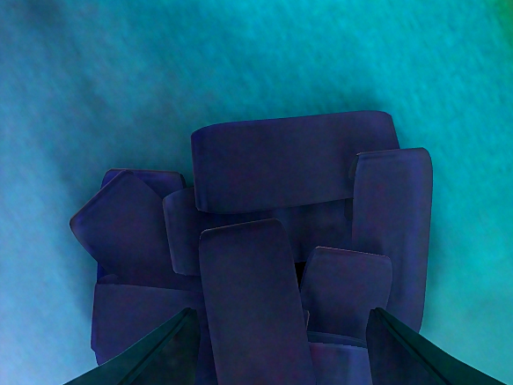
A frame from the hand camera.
Seen from the wrist camera, pixel (303, 89) is offset from the fingertips by 0.7cm to the right.
Counting only the direction the gripper points, pixel (303, 89) is ahead of the jaw tips by 7.8cm.
The TCP must translate sideways to align with pixel (86, 286), by 6.7cm to the left.
Right now, pixel (450, 335) is 8.7cm from the gripper tips.
Along the camera's viewing axis, pixel (86, 286) is 16.3cm out.
